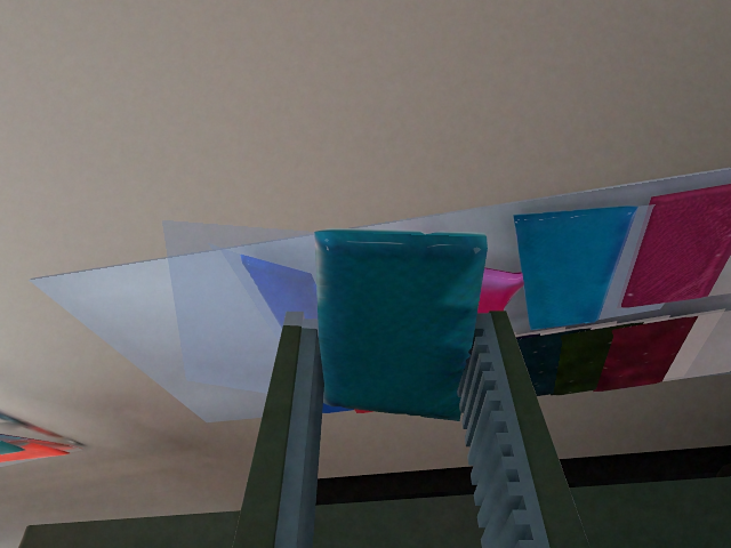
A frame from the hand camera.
What's the remaining forward stroke to the blue packet @ (589, 285)?
62mm

Lateral offset, tool tip to the blue packet @ (589, 285)?
76mm right

